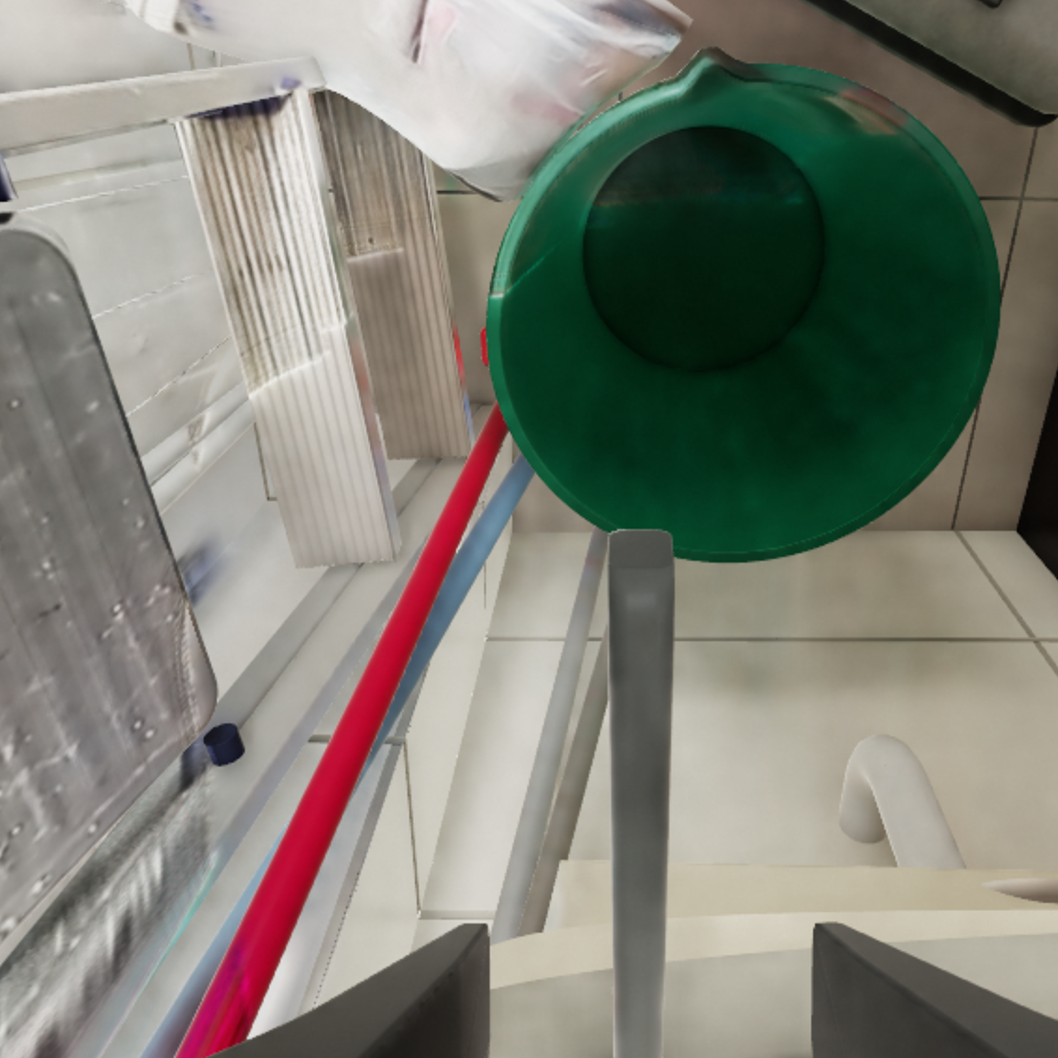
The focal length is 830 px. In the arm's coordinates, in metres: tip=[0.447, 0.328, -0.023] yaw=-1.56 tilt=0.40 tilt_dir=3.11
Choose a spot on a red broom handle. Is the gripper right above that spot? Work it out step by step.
Red broom handle: pixel (350, 754)
Where the gripper would land: (648, 873)
Offset right in the picture ~ -0.146 m
Offset up in the picture ~ -0.238 m (as if seen from straight overhead; perspective puts the point's pixel above the landing spot)
Picture right, in the arm's axes = (cos(yaw), sin(yaw)) = (cos(-1.56), sin(-1.56)) = (0.011, -1.000)
Picture up, in the arm's axes = (-sin(yaw), cos(yaw)) = (1.000, 0.011)
Move = offset right * picture right + offset up * picture up = -0.146 * (0.011, -1.000) + (-0.238) * (1.000, 0.011) = (-0.240, 0.143) m
Target = tip + move = (0.447, 0.328) + (-0.240, 0.143) = (0.207, 0.471) m
Distance to move = sqrt((-0.240)**2 + 0.143**2) = 0.279 m
Lined up (within 0.02 m)? 0.279 >= 0.02, so no
